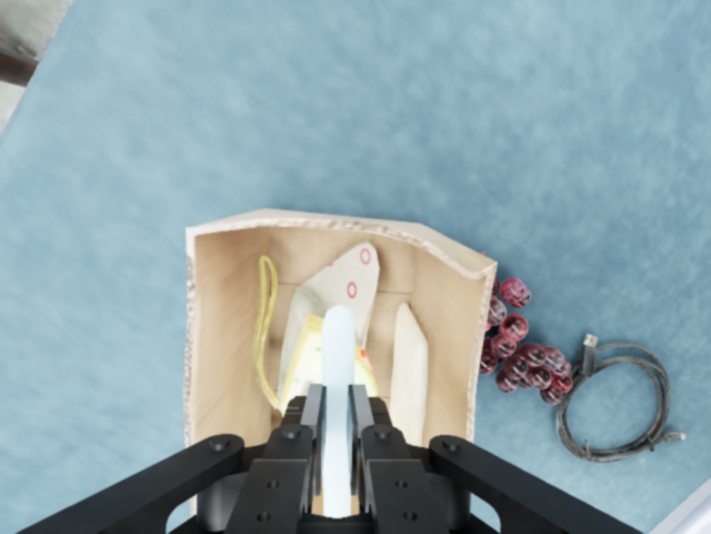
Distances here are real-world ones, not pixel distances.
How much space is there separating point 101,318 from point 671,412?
0.54 metres

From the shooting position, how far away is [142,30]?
28.5 cm

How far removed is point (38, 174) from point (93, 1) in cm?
13.6

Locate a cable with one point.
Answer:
(658, 423)

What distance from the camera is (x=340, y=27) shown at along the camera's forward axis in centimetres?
28.9

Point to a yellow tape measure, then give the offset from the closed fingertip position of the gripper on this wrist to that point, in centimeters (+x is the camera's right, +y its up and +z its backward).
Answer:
(308, 346), offset (-2.6, 0.1, -12.2)

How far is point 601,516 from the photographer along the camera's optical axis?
0.08m

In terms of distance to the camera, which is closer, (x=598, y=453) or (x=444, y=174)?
(x=444, y=174)

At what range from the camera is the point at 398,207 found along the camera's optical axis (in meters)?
0.32

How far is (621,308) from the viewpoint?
0.35 metres

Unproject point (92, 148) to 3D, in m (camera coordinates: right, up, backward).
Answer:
(-0.206, 0.093, -0.302)

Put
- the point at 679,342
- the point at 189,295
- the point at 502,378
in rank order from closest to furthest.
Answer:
the point at 189,295, the point at 502,378, the point at 679,342

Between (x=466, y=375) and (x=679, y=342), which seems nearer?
(x=466, y=375)

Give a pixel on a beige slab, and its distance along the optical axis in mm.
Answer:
[413,415], 259 mm

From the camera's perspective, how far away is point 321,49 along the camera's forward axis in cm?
29.2

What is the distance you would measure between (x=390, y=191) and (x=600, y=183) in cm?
17.7

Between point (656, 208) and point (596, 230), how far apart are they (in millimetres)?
53

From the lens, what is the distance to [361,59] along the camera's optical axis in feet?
0.97

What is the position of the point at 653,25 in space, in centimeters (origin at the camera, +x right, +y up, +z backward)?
(23.0, 18.6, -29.7)

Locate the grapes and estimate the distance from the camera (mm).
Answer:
(542, 367), 319 mm

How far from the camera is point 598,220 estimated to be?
1.081 ft
